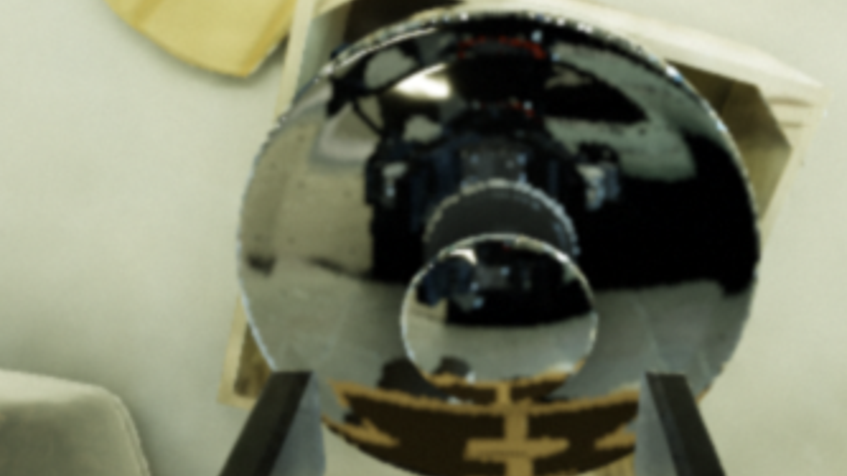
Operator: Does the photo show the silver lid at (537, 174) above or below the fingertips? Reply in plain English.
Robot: The silver lid at (537, 174) appears above the fingertips in the photo.
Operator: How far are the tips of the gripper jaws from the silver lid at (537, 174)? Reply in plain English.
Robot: It's 0.058 m.
